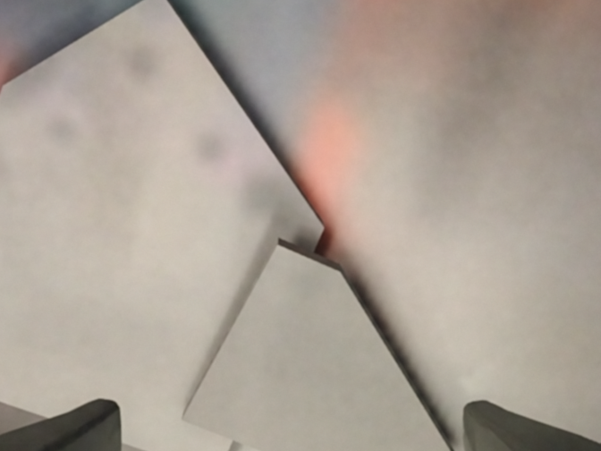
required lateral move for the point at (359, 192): right
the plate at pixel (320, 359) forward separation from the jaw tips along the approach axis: 3.3 cm
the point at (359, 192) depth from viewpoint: 15.9 cm
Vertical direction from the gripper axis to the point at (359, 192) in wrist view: up
